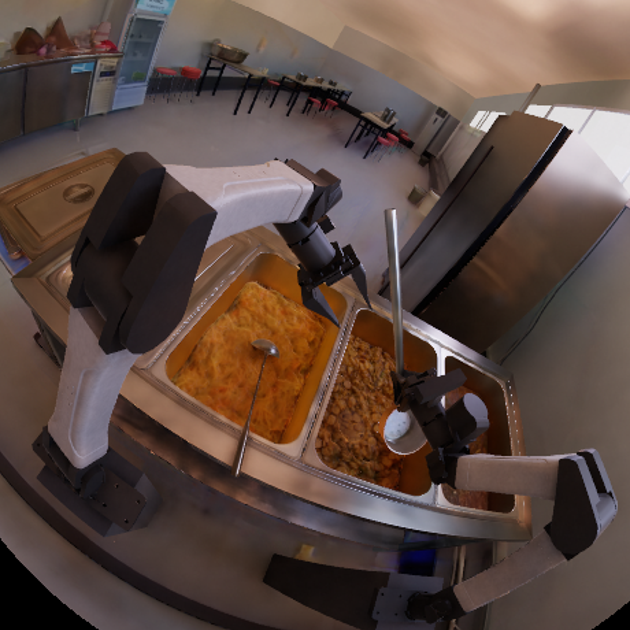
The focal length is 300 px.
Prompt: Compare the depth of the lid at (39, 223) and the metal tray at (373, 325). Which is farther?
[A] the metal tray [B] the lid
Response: [A]

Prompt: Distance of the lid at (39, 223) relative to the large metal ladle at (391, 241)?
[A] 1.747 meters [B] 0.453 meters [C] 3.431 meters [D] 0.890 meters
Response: [D]

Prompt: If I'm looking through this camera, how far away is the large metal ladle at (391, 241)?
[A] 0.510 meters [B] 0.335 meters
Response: [A]

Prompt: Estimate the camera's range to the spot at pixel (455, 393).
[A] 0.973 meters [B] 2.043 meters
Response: [A]

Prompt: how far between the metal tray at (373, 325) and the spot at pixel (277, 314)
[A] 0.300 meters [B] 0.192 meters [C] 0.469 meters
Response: [A]

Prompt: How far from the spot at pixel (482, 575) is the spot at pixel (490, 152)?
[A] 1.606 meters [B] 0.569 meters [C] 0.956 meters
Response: [A]

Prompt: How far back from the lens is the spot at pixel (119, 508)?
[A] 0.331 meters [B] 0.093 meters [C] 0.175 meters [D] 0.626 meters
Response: [A]

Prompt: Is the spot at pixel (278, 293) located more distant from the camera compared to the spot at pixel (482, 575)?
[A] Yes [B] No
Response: [A]

